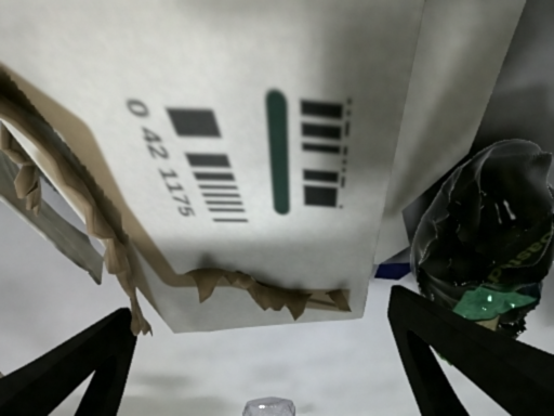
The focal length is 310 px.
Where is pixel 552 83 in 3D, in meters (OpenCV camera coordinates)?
(0.073, -0.033, 0.080)

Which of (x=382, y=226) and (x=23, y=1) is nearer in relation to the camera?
(x=23, y=1)

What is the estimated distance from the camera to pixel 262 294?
0.271 ft

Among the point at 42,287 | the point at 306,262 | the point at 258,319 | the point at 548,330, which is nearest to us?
the point at 306,262

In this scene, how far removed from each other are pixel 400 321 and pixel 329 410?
0.397m

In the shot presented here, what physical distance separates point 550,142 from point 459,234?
0.041m

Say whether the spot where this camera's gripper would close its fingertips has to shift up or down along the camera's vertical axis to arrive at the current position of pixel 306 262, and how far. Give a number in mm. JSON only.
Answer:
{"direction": "up", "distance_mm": 22}

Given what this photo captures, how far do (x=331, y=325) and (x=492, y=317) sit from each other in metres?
0.105

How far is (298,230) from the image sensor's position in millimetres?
68

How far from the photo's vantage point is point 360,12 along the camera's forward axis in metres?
0.037

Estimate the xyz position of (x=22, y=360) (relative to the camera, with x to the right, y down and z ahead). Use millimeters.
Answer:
(-176, 105, 210)

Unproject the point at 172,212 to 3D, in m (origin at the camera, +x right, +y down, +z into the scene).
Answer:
(-0.021, 0.001, 0.061)

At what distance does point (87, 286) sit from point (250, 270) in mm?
106

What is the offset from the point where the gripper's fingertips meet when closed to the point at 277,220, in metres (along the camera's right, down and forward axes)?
(0.005, -0.033, -0.041)

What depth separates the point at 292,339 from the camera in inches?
8.23

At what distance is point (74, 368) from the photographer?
0.074 m

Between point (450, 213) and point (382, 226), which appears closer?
point (450, 213)

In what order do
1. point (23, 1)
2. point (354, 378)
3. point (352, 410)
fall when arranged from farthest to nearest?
point (352, 410) > point (354, 378) > point (23, 1)

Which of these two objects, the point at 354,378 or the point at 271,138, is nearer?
the point at 271,138

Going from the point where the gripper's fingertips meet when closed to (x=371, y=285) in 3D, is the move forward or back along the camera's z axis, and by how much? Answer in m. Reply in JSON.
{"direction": "forward", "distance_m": 0.051}

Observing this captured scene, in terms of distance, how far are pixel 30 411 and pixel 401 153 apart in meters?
0.107

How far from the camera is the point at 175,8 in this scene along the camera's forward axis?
36 millimetres

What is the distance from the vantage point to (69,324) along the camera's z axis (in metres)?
0.172

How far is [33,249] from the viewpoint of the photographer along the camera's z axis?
12.0cm

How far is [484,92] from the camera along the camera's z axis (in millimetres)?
77

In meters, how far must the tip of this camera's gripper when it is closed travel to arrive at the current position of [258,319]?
0.005

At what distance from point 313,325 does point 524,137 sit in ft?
0.485
